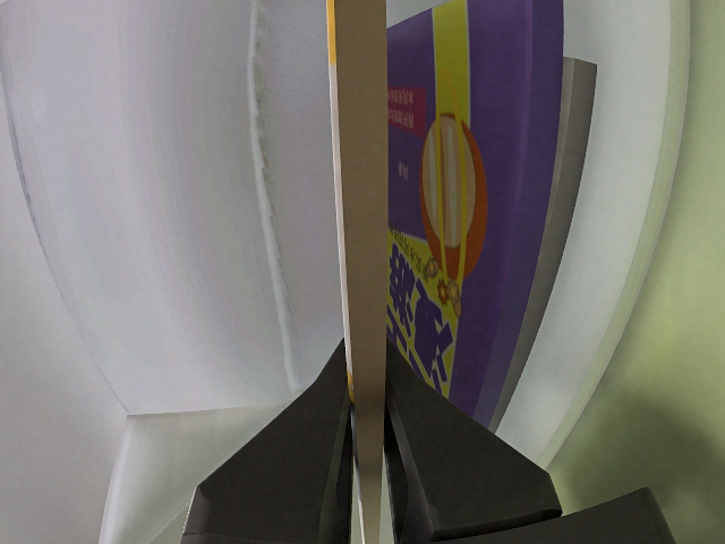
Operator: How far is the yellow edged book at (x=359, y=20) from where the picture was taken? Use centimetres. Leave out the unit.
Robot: 3.9
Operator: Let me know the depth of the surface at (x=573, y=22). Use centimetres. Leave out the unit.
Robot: 5.4
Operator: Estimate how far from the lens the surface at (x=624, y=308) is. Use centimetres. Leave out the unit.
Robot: 6.2
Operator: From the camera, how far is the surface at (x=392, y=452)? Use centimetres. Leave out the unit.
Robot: 9.1
